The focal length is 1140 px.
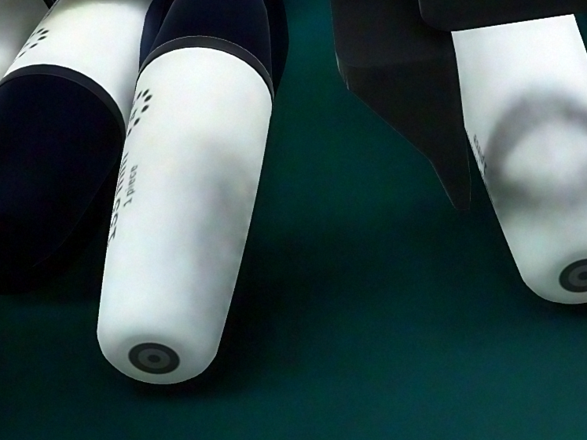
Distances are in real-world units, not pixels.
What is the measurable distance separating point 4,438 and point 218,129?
8.7cm

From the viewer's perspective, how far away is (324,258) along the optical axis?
282 mm

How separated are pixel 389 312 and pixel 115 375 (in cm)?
6.5

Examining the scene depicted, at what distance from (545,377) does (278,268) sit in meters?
0.071

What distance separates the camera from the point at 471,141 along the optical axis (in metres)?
0.284

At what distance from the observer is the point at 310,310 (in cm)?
27.0

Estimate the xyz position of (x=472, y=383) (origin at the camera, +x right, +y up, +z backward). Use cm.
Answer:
(3.9, -3.6, -24.8)

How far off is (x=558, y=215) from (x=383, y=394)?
5.4cm

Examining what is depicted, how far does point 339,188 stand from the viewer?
0.988ft

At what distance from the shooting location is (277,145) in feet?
1.043

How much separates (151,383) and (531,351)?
0.086 m

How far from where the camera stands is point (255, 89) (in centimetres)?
29.3

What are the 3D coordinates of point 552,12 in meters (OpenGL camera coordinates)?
(0.043, 0.035, -0.190)

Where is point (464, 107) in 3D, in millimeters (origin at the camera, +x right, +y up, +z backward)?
(43, 29, -289)

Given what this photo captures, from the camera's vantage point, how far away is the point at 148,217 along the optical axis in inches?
10.03

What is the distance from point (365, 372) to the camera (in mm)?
254

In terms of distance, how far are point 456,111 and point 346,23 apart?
27 millimetres

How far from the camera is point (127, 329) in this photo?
0.788 feet
